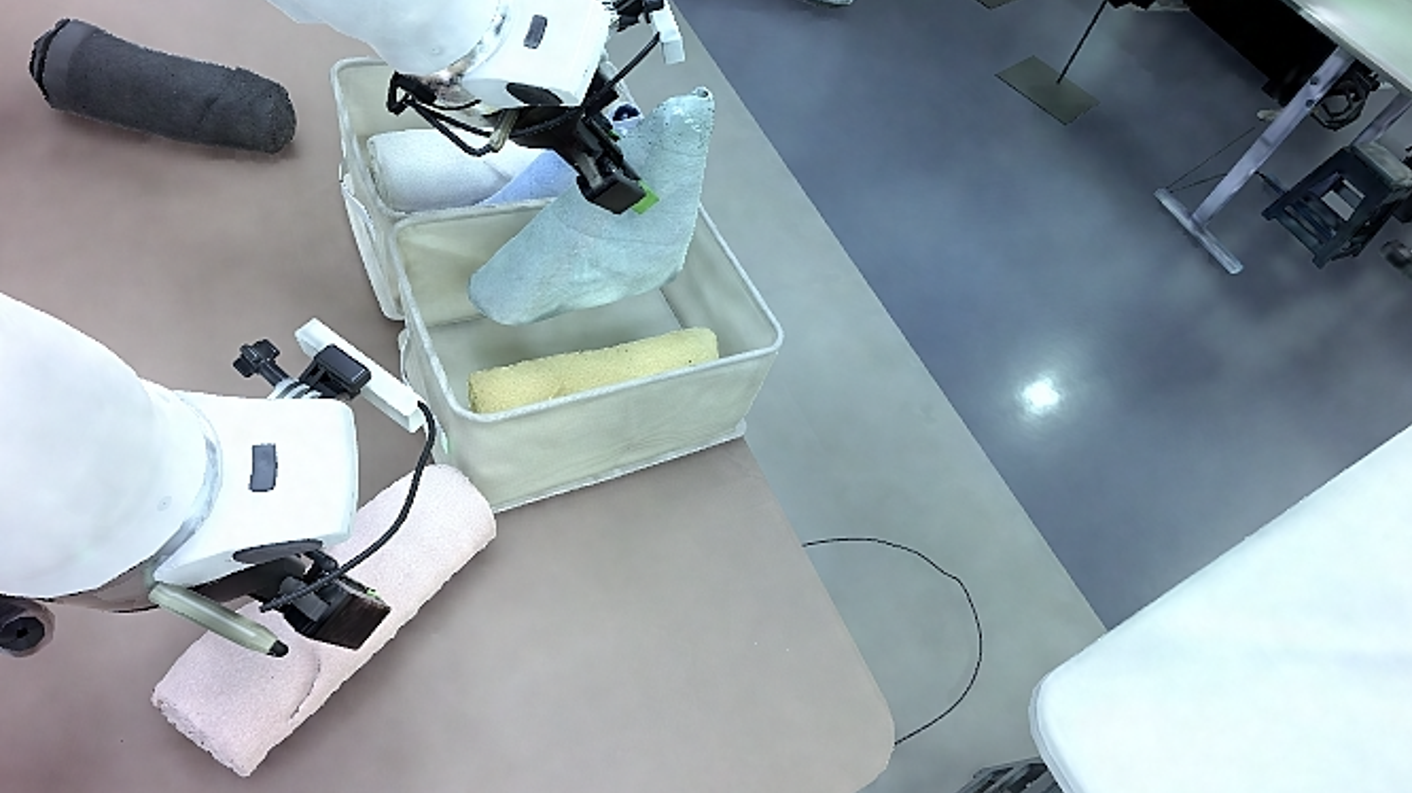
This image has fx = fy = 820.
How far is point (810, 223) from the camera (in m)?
2.510
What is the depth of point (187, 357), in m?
0.705
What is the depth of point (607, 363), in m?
0.724
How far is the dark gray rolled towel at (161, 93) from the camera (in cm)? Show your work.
True size ≈ 8.6 cm
Endpoints: (150, 135), (173, 54)
Size in the image = √((173 − 150)² + (135 − 54)²) = 84 px
Distance from the camera = focal length × true size ÷ size in the image = 820 × 8.6 ÷ 84 = 84.0 cm
